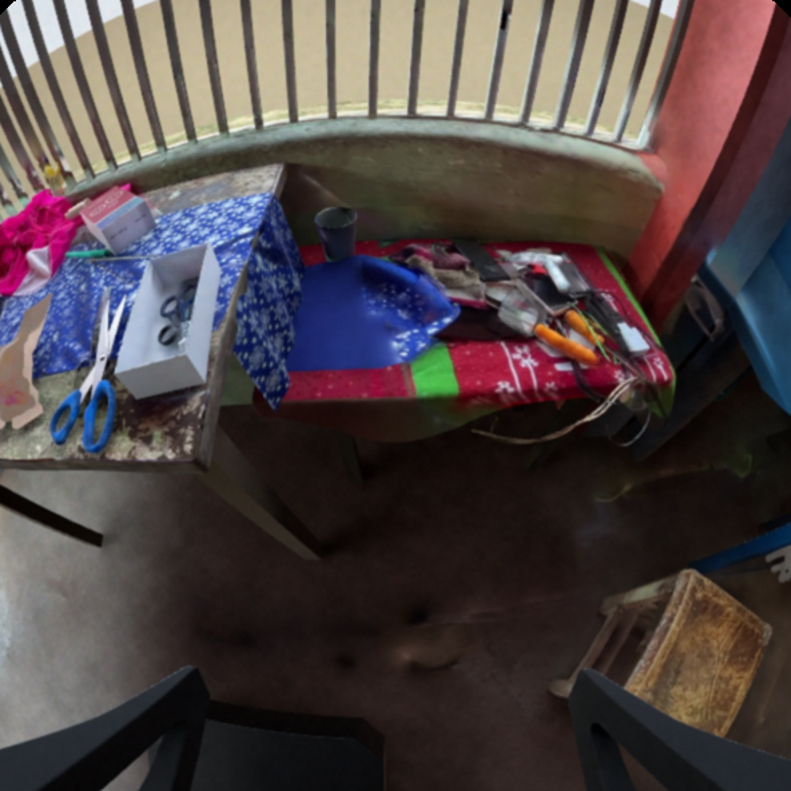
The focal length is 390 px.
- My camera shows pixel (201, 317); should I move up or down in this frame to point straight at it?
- up
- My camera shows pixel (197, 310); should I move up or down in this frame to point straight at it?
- up
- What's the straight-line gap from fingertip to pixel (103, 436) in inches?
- approx. 15.3 in
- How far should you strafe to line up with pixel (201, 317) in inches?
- left by 7.9 in
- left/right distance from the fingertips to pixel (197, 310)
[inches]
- left by 7.9 in
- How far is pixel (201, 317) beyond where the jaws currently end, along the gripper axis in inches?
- approx. 12.6 in
